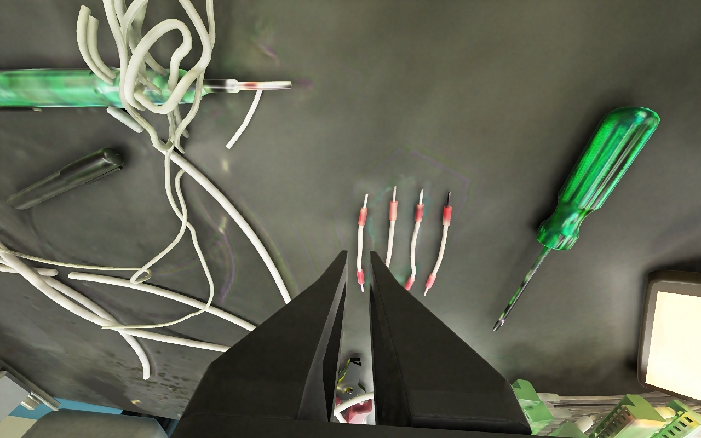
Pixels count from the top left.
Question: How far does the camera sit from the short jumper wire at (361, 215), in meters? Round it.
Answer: 0.13 meters

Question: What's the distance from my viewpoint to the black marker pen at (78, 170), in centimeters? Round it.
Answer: 11 centimeters

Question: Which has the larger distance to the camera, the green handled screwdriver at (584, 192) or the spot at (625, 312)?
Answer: The spot at (625, 312)

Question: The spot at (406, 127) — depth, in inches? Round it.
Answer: 4 inches

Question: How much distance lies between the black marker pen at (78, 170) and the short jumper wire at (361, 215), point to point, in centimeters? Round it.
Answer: 14 centimeters

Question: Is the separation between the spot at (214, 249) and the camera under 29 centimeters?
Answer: Yes

